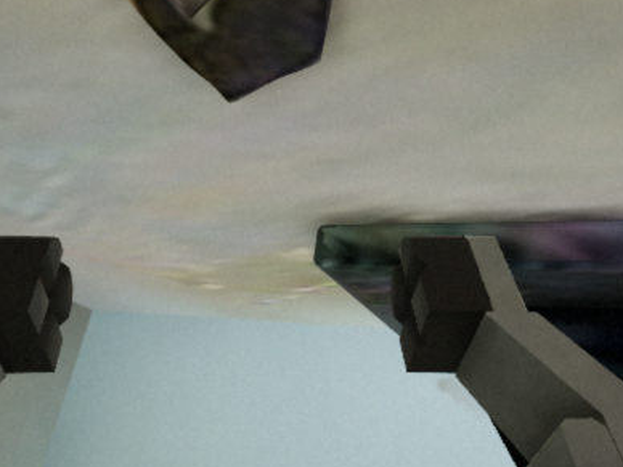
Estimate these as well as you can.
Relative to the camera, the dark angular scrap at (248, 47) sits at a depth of one hundred forty-six millimetres.
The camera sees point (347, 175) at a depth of two hundred ten millimetres.
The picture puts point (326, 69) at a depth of one hundred fifty-six millimetres.
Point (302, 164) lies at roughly two hundred seven millimetres from the camera.
